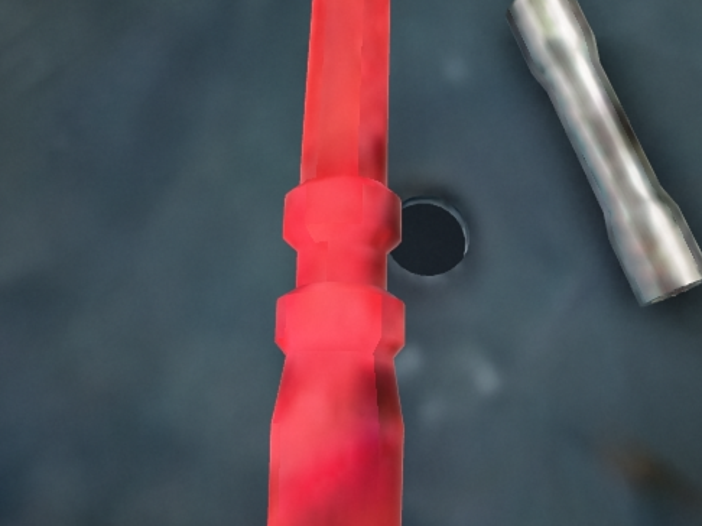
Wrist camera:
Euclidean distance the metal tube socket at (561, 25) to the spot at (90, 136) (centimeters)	10.6
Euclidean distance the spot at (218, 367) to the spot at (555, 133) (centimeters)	9.1
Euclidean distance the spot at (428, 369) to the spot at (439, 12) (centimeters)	8.5
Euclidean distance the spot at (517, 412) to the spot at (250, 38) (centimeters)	10.5
